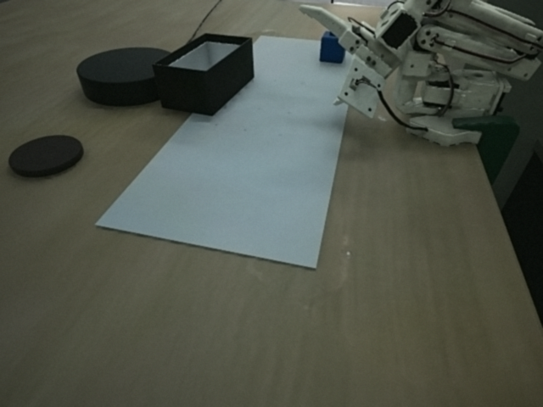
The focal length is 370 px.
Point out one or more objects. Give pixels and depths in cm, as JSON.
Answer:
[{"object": "white paper sheet", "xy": [223, 186], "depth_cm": 39.4}, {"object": "black box", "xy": [202, 80], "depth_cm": 47.8}]

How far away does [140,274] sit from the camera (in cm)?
30.8

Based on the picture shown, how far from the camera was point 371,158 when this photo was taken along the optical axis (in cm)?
44.2

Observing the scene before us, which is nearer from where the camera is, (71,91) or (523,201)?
(71,91)

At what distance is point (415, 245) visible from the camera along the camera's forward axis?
13.21 inches

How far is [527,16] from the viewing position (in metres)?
0.981

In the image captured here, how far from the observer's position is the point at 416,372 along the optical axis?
0.248 m

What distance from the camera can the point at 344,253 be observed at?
1.075 ft

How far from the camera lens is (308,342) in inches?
10.35

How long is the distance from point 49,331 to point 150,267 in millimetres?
83

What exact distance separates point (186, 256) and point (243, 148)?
17.5 cm

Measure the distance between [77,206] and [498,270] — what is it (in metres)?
0.396

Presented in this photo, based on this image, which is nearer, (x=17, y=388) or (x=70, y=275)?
(x=17, y=388)

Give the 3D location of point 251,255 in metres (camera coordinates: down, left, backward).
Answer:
(0.045, 0.017, -0.321)

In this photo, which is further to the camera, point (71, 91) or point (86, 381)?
point (71, 91)

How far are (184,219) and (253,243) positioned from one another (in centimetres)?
7.4

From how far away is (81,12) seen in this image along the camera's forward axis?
923mm

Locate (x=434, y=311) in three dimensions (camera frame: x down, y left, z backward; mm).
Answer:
(83, -125, -284)
